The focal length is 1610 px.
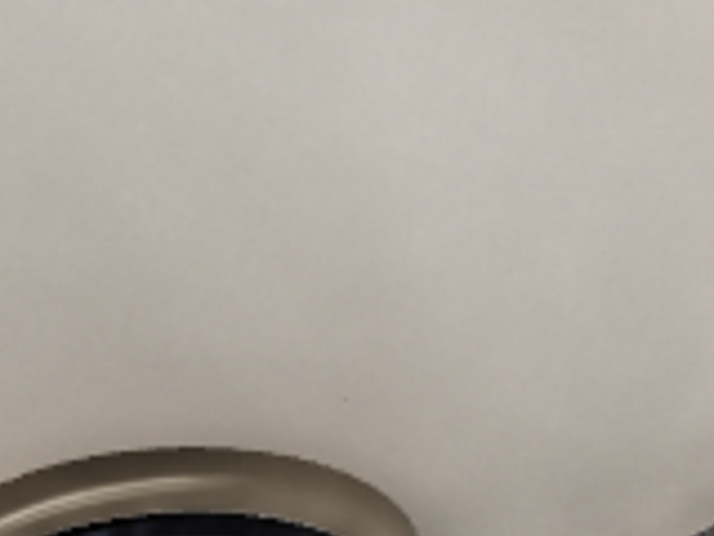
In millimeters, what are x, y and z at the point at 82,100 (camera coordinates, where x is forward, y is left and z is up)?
(91, 16, 10)

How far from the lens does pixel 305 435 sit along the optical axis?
0.117 metres

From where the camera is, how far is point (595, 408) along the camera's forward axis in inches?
4.83

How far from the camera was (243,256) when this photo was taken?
0.336ft

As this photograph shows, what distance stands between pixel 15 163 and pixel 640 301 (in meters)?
0.047

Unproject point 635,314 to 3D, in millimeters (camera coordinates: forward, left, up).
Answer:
(118, -19, -3)

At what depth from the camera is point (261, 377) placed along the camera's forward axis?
0.111 meters

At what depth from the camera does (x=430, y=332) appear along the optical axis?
0.366ft

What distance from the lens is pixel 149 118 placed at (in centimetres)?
9.3

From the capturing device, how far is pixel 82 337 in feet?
0.346

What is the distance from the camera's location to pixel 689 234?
0.384 feet

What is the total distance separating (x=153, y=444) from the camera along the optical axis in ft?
0.379

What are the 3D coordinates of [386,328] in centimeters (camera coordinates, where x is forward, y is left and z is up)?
(11.0, -0.2, -0.4)
